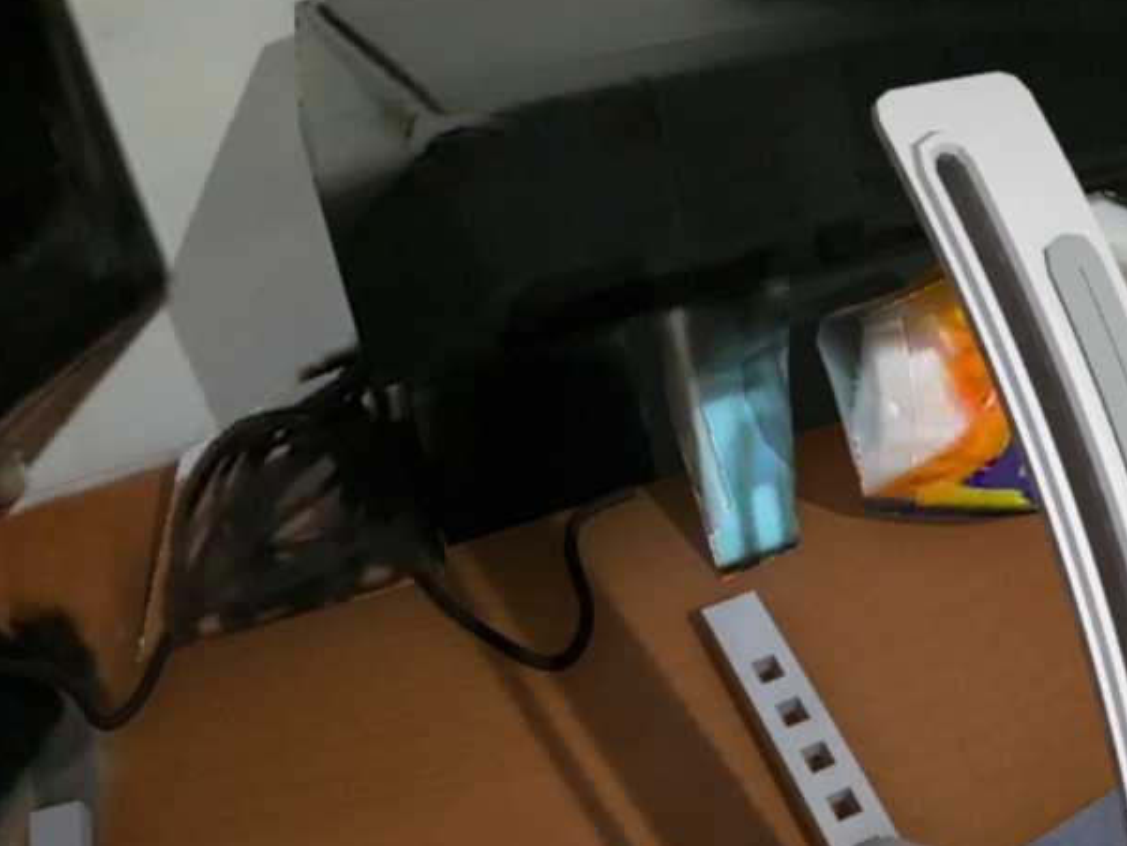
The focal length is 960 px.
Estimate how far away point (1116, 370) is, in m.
0.080
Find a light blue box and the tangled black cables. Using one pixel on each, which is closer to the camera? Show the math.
Light blue box: pixel (734, 374), depth ≈ 23.1 cm
Tangled black cables: pixel (349, 453), depth ≈ 25.4 cm
Depths: 23.1 < 25.4
Closer: light blue box
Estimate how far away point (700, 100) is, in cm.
15.7
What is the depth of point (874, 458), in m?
0.207
